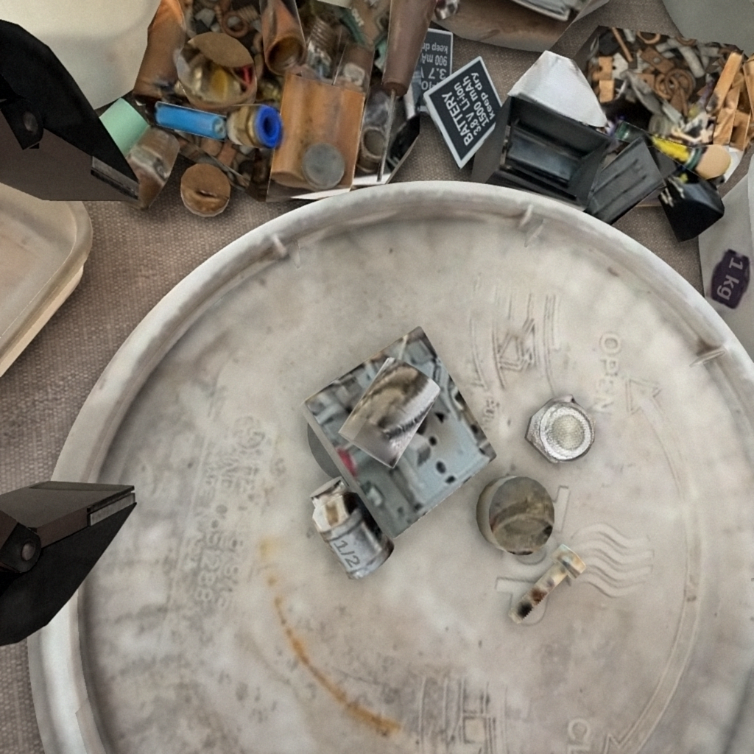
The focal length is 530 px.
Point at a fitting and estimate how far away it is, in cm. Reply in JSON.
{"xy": [261, 126], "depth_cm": 28.0}
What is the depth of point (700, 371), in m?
0.35
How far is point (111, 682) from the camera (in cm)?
25.0
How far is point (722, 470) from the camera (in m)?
0.35
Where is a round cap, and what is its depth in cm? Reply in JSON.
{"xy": [520, 501], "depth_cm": 29.7}
